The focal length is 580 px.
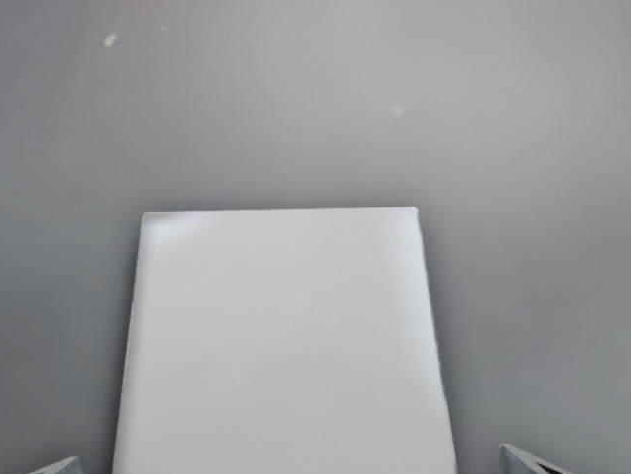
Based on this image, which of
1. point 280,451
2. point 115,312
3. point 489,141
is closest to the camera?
point 280,451

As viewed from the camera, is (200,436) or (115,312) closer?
(200,436)

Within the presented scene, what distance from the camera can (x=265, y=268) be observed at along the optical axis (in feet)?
0.45

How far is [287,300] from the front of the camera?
134mm

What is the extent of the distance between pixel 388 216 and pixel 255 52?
0.253 feet

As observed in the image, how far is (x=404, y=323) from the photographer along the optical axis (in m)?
0.13

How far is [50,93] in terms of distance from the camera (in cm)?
17.6

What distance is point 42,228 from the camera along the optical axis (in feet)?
0.50

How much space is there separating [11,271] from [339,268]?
8.4cm

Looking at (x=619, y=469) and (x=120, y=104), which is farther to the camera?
(x=120, y=104)

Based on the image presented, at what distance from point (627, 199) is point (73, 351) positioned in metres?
0.15

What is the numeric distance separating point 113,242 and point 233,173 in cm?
3.7

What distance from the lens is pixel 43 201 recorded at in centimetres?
15.7

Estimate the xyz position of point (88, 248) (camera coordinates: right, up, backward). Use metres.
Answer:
(-0.059, -0.003, -0.151)

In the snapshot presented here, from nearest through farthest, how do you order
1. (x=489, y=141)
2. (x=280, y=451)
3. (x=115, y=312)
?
(x=280, y=451)
(x=115, y=312)
(x=489, y=141)

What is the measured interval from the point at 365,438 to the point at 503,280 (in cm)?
5.6

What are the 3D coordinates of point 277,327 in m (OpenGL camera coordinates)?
(-0.009, -0.020, -0.131)

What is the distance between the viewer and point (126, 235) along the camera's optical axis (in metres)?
0.15

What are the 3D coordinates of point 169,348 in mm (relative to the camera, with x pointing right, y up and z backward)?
(-32, -25, -128)

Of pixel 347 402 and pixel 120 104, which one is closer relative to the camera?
pixel 347 402

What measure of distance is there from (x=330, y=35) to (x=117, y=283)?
10.5 cm

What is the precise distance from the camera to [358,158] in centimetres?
16.6

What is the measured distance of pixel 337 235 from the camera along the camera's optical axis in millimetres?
143
